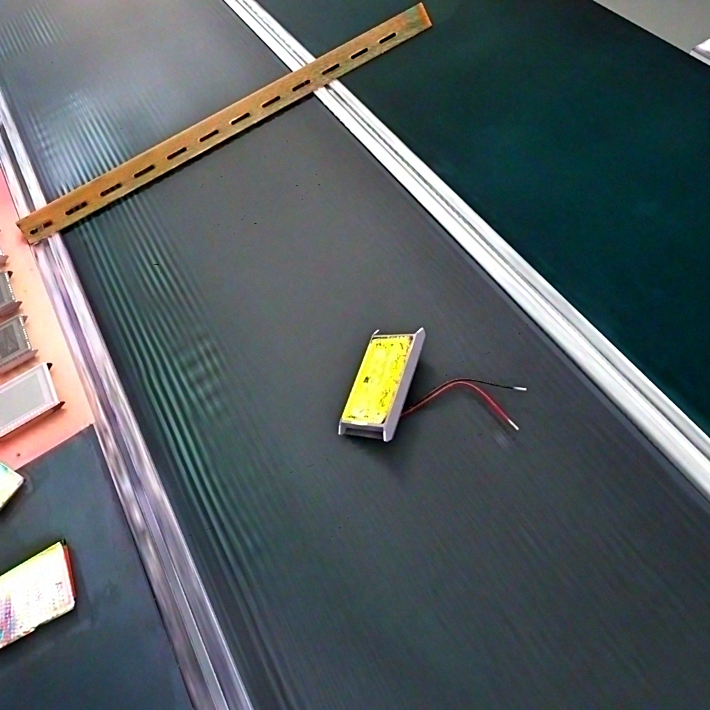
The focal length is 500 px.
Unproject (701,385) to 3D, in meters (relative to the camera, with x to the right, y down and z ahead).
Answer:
(0.316, 0.028, 0.452)

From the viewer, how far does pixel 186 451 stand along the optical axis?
49.5 cm

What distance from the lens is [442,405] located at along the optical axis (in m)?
0.482

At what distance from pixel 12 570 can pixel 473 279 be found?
20.85 inches

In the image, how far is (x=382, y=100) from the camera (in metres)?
0.684

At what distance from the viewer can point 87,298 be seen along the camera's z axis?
60.2cm

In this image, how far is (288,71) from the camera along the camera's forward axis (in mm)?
751

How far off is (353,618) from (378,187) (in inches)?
18.81

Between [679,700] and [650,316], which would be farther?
[650,316]

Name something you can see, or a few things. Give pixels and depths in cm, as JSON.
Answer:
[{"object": "yellow battery pack", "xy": [389, 383], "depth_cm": 45.9}, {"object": "silver rectangular module", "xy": [32, 387], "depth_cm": 53.0}, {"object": "brown slotted bar", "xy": [401, 22], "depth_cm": 73.0}]

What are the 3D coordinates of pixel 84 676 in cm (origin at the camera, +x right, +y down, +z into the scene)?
(-22.5, 26.7, 41.2)

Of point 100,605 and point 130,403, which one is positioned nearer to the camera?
point 100,605

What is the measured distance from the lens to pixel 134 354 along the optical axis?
0.556 metres

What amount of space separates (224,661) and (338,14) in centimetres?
88.5

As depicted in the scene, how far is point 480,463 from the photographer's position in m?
0.452

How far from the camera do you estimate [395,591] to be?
1.359 ft

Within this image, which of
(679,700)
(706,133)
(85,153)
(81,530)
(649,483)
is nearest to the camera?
(679,700)

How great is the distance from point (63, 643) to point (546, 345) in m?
0.515
